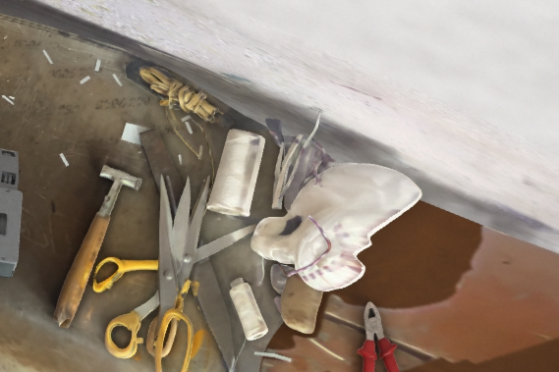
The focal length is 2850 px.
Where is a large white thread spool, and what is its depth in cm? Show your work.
Position in the image: (237, 167)
Edges: (227, 213), (245, 130)
Size in pixels = √((245 − 227)² + (213 − 130)²) = 85 px
Actual size ≈ 12.0 cm
Distance = focal length × actual size / size in pixels = 2850 × 12.0 / 85 = 402.4 cm
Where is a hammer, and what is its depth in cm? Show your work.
Position in the image: (84, 267)
Edges: (63, 327), (123, 171)
Size in pixels = √((123 − 63)² + (327 − 171)²) = 167 px
Actual size ≈ 23.0 cm
Distance = focal length × actual size / size in pixels = 2850 × 23.0 / 167 = 392.5 cm
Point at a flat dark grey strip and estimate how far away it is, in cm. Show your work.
Position in the image: (215, 301)
Edges: (196, 262), (232, 367)
Size in pixels = √((232 − 196)² + (367 − 262)²) = 111 px
Actual size ≈ 15.2 cm
Distance = focal length × actual size / size in pixels = 2850 × 15.2 / 111 = 390.3 cm
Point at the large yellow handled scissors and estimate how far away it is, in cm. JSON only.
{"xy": [172, 255], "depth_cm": 385.4}
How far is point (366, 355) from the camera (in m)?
3.825
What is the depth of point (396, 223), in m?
3.899
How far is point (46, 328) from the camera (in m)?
3.856
